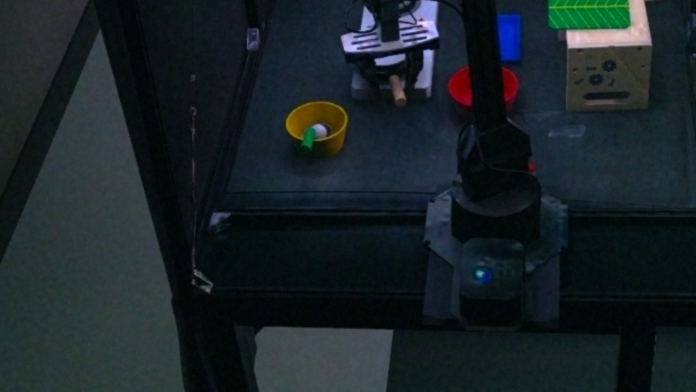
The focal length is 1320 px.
Operator: I wonder if pixel [330, 169] is further away from the camera than pixel [4, 8]. Write 1 for yes and 0 for no.
Robot: 0
Operator: Give me the depth of the wooden structure at pixel [593, 70]. Tell me briefly.
Robot: Close to 2.06 metres.
Operator: Could you estimate how far the pan at pixel [394, 88] is from the camera? Tell me briefly.
Robot: Roughly 2.11 metres.
